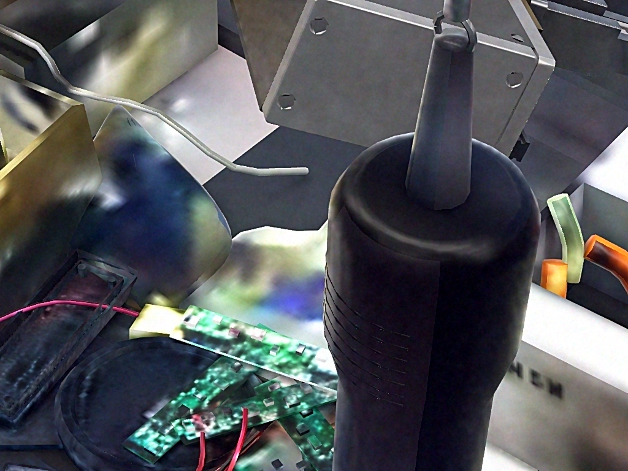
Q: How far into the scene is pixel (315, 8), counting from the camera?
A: around 18.6in
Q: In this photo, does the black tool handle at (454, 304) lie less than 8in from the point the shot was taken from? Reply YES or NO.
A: NO
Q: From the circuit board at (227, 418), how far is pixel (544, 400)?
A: around 7.5in
